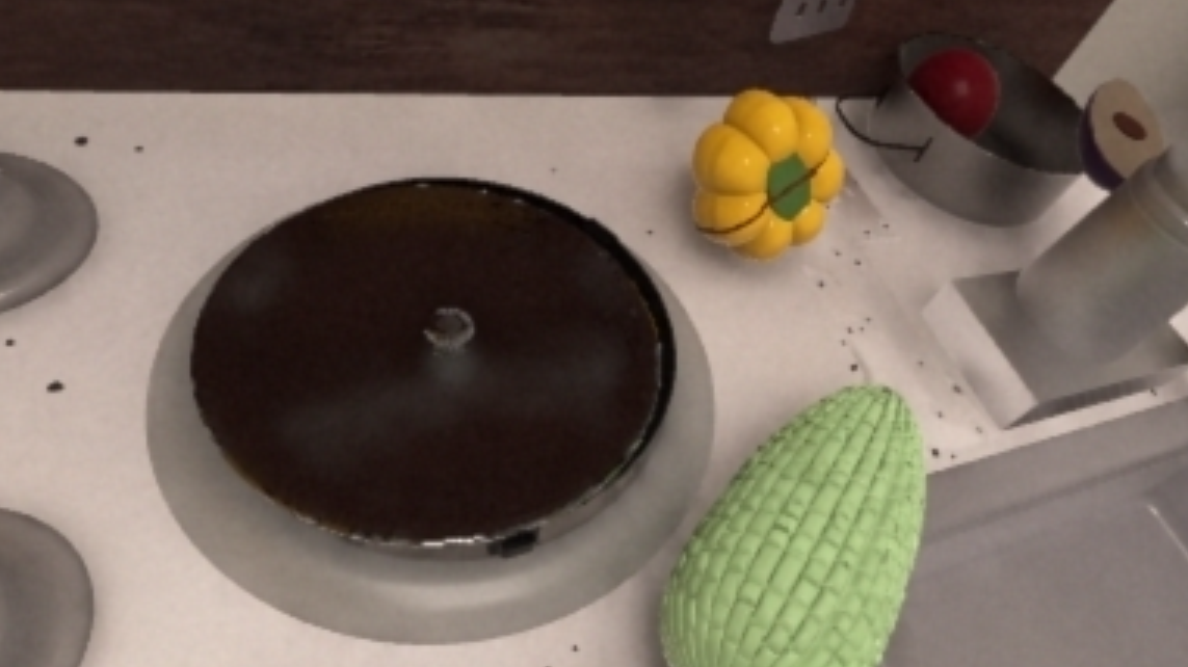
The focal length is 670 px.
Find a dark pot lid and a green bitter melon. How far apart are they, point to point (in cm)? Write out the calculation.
Dark pot lid: pixel (360, 394), depth ≈ 13.2 cm
Green bitter melon: pixel (784, 606), depth ≈ 11.0 cm
Difference across the image ≈ 8.8 cm
Depth difference = 13.2 − 11.0 = 2.2 cm
Straight-line distance = √(difference across the image² + depth difference²) = √(8.8² + 2.2²) = 9.1 cm
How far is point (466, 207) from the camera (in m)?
0.17
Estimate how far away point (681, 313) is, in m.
0.19
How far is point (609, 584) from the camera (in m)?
0.14
